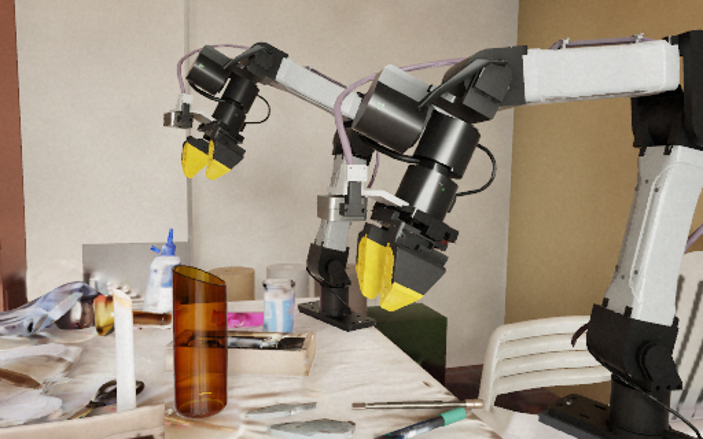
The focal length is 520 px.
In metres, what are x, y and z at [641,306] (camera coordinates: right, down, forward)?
(0.318, 0.095, 0.571)

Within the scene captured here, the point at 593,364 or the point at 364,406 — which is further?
the point at 593,364

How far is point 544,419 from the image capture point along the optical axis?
2.213 ft

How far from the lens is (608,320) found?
23.72 inches

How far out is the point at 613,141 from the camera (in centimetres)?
217.8

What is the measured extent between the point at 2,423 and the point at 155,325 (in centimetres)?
39.2

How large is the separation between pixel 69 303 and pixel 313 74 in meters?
0.64

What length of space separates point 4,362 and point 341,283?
0.58 metres

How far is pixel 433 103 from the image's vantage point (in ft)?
1.78

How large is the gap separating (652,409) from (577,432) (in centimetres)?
9.4

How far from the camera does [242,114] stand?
96.3cm

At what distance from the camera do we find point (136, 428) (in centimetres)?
47.4

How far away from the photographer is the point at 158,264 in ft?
3.65

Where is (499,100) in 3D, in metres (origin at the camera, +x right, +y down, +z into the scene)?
(0.143, -0.115, 0.505)

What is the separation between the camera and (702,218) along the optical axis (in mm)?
1805

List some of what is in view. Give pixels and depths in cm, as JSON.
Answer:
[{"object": "cylindrical can", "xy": [279, 306], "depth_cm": 93.5}, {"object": "amber glass cylinder", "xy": [206, 306], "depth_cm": 64.5}, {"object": "wooden tray", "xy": [239, 360], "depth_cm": 80.4}, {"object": "crumpled rag", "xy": [61, 297], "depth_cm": 99.3}]

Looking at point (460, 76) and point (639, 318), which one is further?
point (639, 318)

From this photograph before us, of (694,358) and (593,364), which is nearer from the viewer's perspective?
(694,358)
